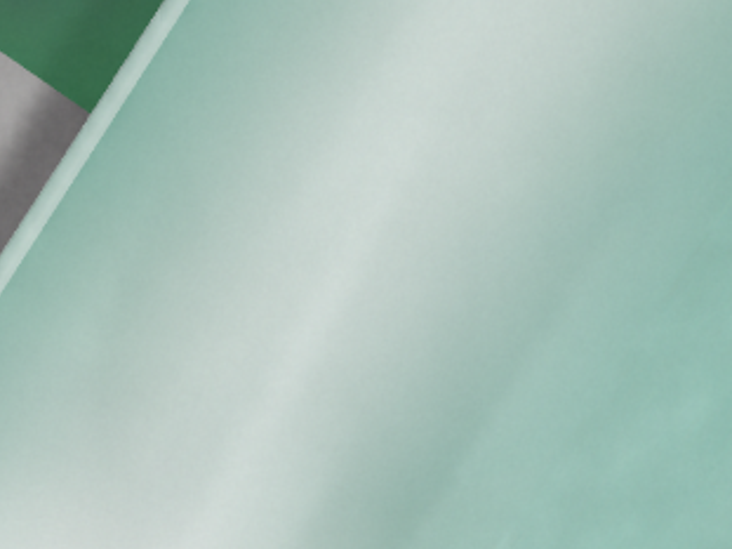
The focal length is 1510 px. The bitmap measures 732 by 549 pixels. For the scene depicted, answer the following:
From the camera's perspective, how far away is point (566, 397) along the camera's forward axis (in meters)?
0.199

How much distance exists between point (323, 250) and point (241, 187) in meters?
0.013

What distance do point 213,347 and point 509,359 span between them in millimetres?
38

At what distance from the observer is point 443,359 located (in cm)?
19.6

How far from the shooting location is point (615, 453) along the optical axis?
20.0cm

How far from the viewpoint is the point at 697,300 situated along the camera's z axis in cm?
20.1

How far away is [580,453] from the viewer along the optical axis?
199mm

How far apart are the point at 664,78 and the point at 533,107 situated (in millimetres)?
17

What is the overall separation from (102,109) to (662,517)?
3.49 inches

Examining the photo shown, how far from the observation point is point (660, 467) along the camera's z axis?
20.1 centimetres

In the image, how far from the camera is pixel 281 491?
0.194 metres

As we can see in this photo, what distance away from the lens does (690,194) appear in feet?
0.656

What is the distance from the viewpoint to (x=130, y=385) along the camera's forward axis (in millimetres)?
191

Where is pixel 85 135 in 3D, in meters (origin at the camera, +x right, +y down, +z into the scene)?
(-0.035, -0.018, 0.189)

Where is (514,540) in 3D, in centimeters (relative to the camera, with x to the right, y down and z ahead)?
(1.9, 3.4, 19.8)

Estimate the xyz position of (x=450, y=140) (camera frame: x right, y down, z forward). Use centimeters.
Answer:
(1.0, -1.7, 19.6)
